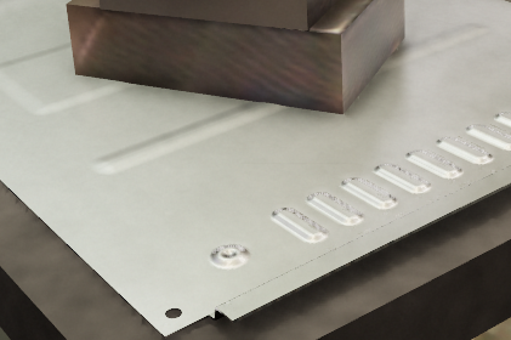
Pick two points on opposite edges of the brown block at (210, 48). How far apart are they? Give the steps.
True span ~ 13.3 cm
Edges: (72, 58), (405, 35)
Span in the image = sqrt((405 - 72)**2 + (58 - 35)**2) = 334 px
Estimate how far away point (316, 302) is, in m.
0.29
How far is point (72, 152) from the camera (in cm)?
37.5
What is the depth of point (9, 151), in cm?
37.9
